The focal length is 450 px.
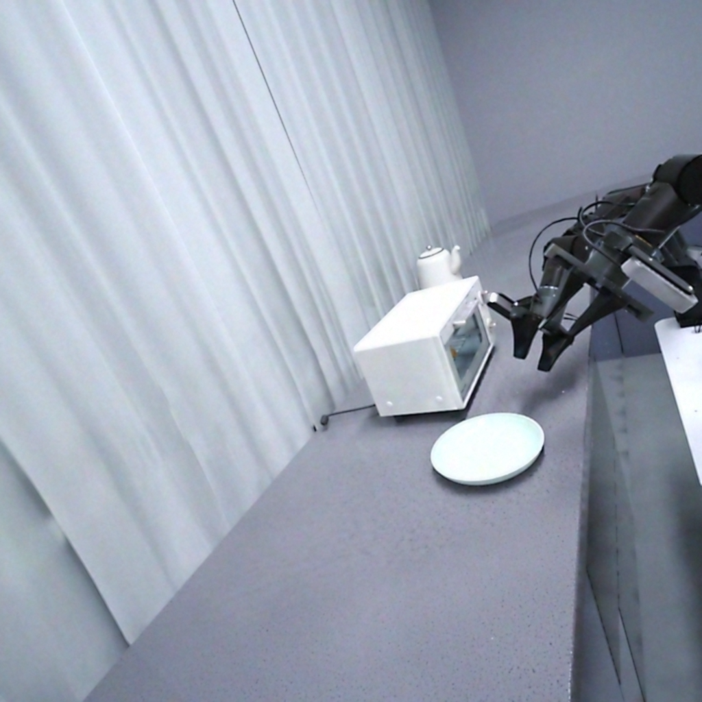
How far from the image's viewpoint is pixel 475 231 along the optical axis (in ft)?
8.629

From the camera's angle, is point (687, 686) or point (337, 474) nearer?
point (337, 474)

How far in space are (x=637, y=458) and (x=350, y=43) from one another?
1955 millimetres

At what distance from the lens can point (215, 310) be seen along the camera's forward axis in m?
0.965

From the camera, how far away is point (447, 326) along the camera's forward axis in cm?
92.1

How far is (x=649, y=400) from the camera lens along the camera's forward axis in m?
2.119

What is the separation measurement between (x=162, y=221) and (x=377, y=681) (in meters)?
0.837

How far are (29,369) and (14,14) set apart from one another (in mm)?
581

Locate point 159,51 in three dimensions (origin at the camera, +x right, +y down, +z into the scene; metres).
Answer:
(-0.394, -0.616, 0.933)

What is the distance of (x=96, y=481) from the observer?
0.714 meters

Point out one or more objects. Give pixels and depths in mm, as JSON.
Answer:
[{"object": "light green plate", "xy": [514, 441], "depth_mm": 809}, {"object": "white toaster oven", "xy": [424, 373], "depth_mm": 930}]

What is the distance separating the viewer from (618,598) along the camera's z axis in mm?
925

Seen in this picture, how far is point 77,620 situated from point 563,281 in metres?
0.850

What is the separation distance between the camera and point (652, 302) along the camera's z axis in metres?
2.350

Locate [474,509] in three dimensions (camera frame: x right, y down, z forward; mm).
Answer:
(191, 244, 701)

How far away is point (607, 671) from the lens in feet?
2.326

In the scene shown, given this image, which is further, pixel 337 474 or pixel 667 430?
pixel 667 430
